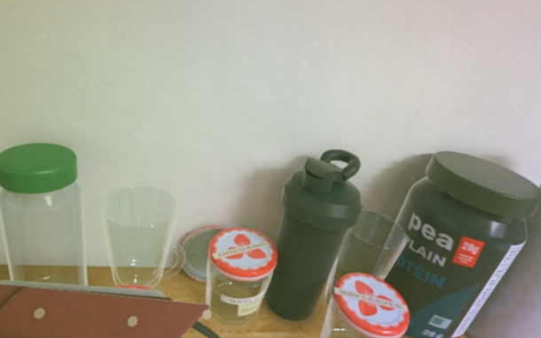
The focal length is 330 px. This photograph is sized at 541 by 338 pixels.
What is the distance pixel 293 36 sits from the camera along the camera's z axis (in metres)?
0.347

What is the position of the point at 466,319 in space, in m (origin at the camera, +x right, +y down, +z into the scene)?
(0.245, 0.189, 0.412)

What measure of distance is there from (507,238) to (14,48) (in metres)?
0.535

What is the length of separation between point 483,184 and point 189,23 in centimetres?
35.0

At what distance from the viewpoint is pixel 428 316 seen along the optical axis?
1.346 feet

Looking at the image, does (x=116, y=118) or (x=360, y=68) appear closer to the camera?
(x=116, y=118)

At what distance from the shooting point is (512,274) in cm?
41.3

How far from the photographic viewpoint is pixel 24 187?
0.932 ft

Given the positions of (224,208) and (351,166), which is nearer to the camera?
(351,166)

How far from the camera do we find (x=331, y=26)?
34.9 cm

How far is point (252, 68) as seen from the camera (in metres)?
0.354

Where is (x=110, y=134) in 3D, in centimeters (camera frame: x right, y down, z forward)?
(-17.6, -3.8, 36.0)

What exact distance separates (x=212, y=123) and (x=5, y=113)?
207 millimetres

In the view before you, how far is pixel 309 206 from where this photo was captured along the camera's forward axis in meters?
0.341

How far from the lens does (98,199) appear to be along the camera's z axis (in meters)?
0.393

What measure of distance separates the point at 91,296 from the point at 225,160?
0.807 ft

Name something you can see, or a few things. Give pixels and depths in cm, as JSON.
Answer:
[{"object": "glass jar", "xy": [233, 295], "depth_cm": 36.7}, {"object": "tall clear glass", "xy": [138, 218], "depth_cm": 38.3}]
